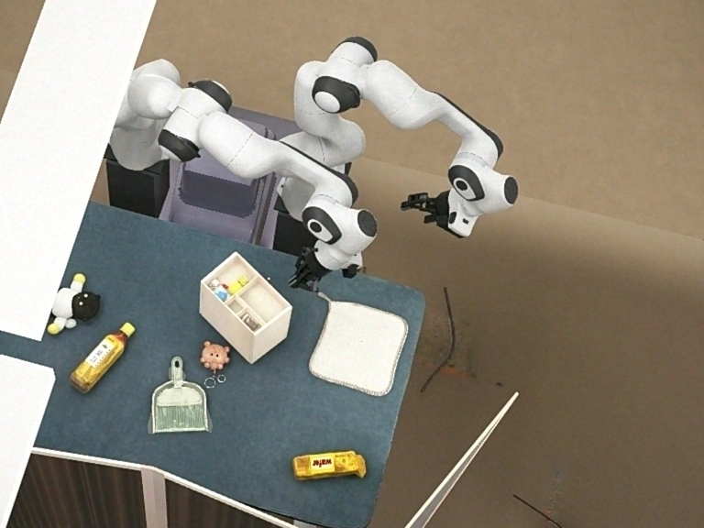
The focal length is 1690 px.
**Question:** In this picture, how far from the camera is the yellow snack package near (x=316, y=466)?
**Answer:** about 4.41 meters

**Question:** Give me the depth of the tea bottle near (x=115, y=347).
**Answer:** about 4.46 meters

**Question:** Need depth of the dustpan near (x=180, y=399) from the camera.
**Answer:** about 4.47 meters

